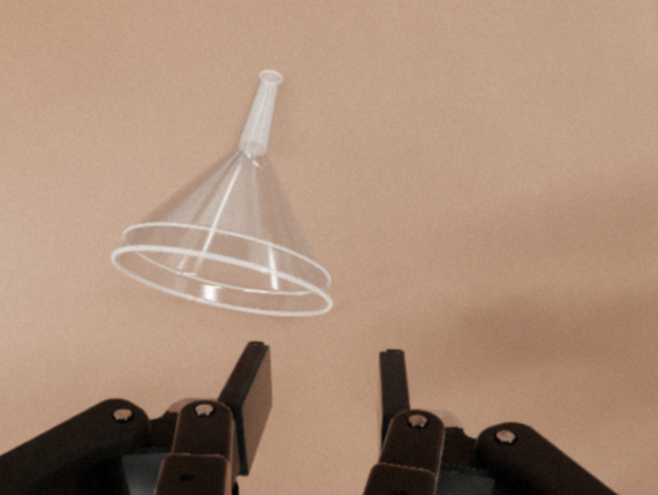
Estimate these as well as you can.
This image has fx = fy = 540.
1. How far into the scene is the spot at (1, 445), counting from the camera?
30.8 centimetres
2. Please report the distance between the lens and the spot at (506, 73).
25.9 centimetres
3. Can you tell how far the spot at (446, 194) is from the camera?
26.7 centimetres
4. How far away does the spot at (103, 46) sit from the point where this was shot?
28.2 centimetres
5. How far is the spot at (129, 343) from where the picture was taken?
29.1 centimetres
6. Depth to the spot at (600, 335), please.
26.2 centimetres
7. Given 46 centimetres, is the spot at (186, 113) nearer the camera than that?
yes
